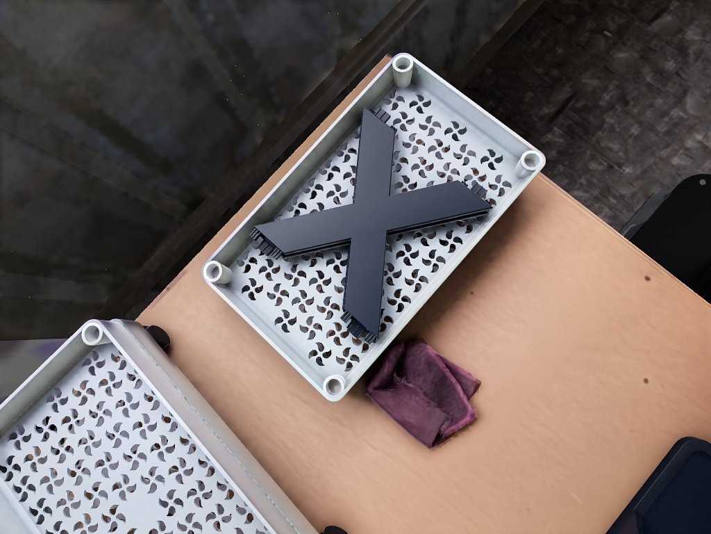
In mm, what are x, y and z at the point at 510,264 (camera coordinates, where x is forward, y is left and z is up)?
(392, -155, 2)

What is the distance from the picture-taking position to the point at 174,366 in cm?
37.0

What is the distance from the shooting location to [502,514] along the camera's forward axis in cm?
35.9

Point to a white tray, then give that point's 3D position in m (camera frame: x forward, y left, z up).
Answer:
(469, 113), at (0.373, -0.108, 0.145)

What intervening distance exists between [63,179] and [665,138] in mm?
1563

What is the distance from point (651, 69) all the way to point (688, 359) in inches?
52.71

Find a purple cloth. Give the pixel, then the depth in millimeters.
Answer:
[420,373], 369 millimeters

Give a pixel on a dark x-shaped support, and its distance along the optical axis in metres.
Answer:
(431, 225), 0.359 metres

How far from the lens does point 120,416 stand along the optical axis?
34.2 cm

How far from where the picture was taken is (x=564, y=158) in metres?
1.259

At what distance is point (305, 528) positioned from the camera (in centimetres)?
33.1

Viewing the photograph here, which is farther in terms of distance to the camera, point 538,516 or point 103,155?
point 103,155

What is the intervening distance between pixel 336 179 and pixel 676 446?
39.4 centimetres

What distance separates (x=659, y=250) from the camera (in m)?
0.833

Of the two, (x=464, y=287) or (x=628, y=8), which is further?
(x=628, y=8)

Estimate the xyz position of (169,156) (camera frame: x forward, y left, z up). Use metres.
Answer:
(0.545, 0.259, 0.154)

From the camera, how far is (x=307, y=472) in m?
0.379

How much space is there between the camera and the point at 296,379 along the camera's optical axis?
0.393 meters

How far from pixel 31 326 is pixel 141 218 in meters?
0.217

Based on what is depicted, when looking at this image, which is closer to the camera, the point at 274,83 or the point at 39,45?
the point at 39,45
